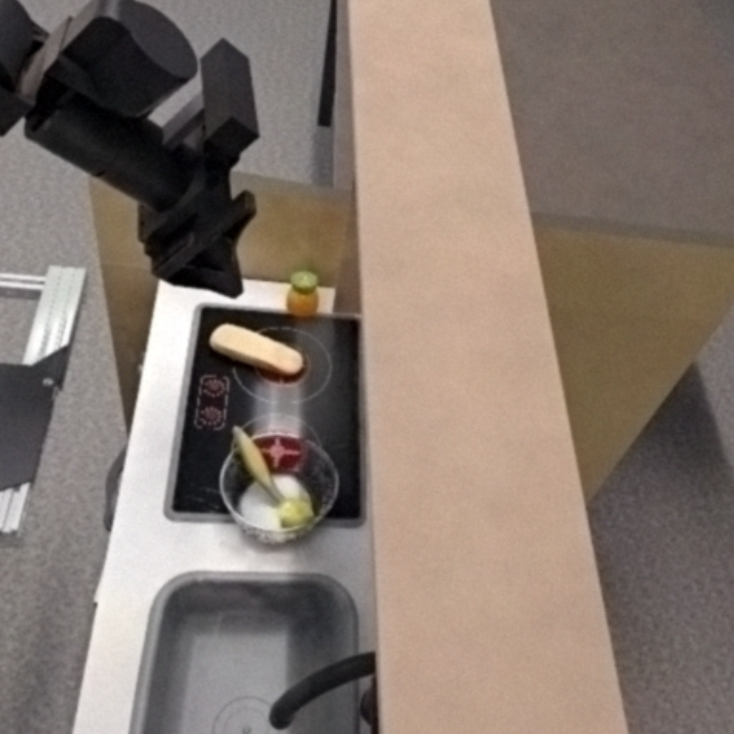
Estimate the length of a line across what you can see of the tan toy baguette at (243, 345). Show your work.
True span ≈ 10.4 cm
Opposite edges: (212, 333), (302, 367)
Span in pixels = sqrt((302 - 212)^2 + (367 - 333)^2) = 96 px
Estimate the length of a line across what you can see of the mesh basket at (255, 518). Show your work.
True span ≈ 10.9 cm
Opposite edges: (238, 523), (316, 445)
Span in pixels = sqrt((316 - 238)^2 + (523 - 445)^2) = 110 px
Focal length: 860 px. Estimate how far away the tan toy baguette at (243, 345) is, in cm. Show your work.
Depth = focal length * true span / span in pixels = 860 * 10.4 / 96 = 93.2 cm
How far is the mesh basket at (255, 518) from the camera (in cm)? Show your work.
Depth = focal length * true span / span in pixels = 860 * 10.9 / 110 = 85.2 cm
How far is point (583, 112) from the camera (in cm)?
139.8
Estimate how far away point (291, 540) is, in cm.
81.1
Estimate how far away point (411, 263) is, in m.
0.48
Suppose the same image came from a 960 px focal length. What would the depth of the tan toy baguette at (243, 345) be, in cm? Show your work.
Depth = focal length * true span / span in pixels = 960 * 10.4 / 96 = 104.0 cm
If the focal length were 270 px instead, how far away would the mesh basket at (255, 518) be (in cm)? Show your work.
Depth = focal length * true span / span in pixels = 270 * 10.9 / 110 = 26.8 cm
